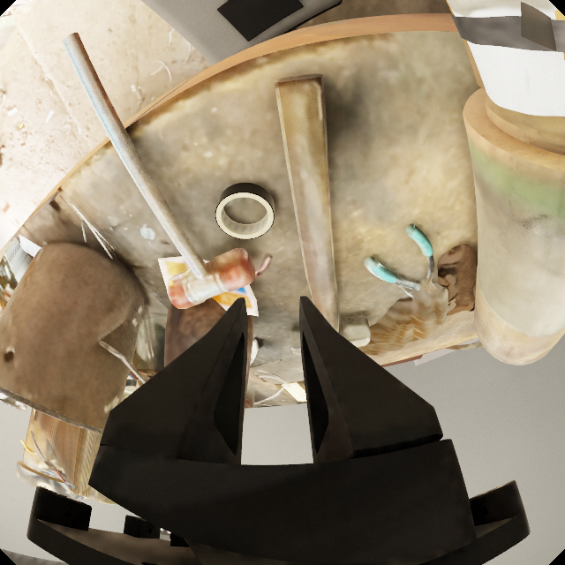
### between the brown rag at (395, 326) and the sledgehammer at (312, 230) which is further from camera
brown rag

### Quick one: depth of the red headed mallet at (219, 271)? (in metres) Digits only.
0.223

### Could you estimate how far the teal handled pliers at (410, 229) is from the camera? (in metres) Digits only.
0.225

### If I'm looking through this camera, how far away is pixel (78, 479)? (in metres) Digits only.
0.255

